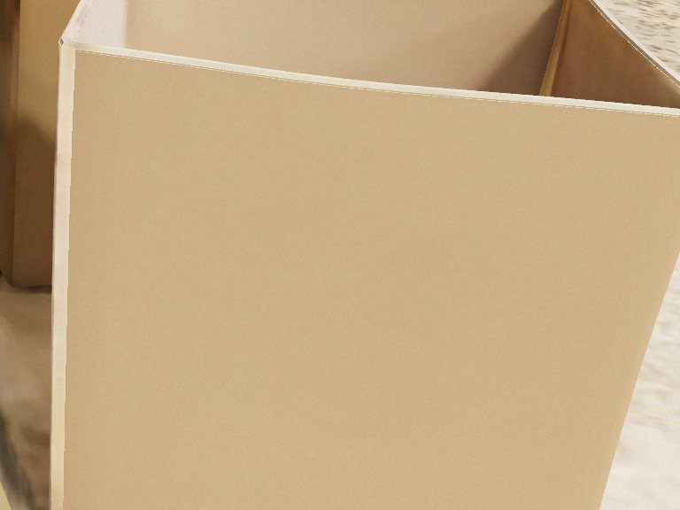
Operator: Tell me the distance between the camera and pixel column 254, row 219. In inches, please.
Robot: 8.0 inches.
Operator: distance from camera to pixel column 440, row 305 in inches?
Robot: 8.3 inches.
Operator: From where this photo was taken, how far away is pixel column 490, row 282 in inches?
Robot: 8.2 inches.
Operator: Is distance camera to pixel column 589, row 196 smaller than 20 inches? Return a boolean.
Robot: True
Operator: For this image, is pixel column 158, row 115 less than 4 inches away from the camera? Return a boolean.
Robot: False
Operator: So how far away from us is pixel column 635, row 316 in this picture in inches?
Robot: 8.4 inches.
